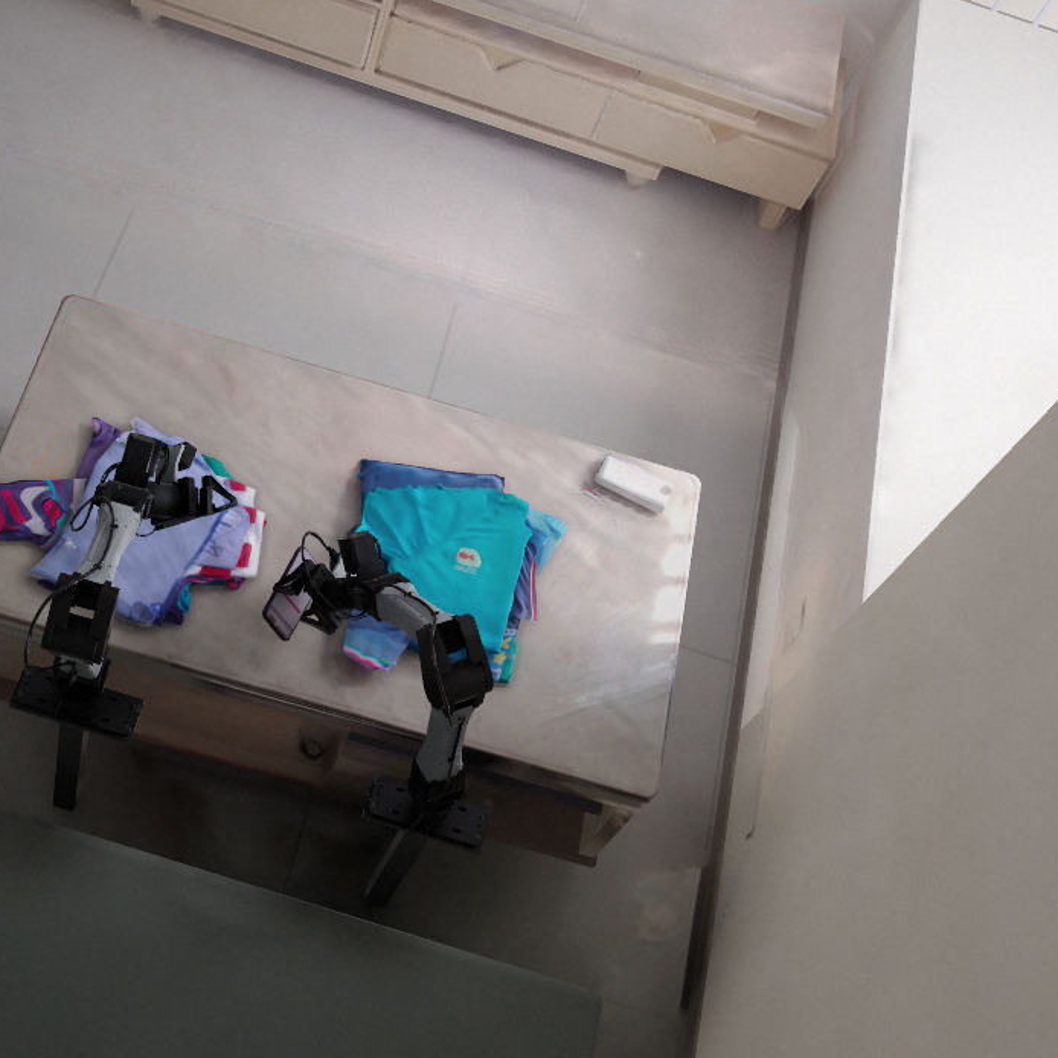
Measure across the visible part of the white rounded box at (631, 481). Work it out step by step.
Actual size ≈ 14.5 cm
Edges: (600, 466), (667, 499)
Apparent size = √((667 − 600)² + (499 − 466)²) = 75 px
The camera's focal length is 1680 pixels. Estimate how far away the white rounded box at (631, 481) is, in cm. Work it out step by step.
Depth = focal length × actual size ÷ apparent size = 1680 × 14.5 ÷ 75 = 324.8 cm
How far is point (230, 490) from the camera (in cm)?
310.0
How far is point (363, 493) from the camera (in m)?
3.145
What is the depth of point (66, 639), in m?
2.470
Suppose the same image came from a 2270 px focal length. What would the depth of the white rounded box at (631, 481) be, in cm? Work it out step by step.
Depth = focal length × actual size ÷ apparent size = 2270 × 14.5 ÷ 75 = 438.9 cm
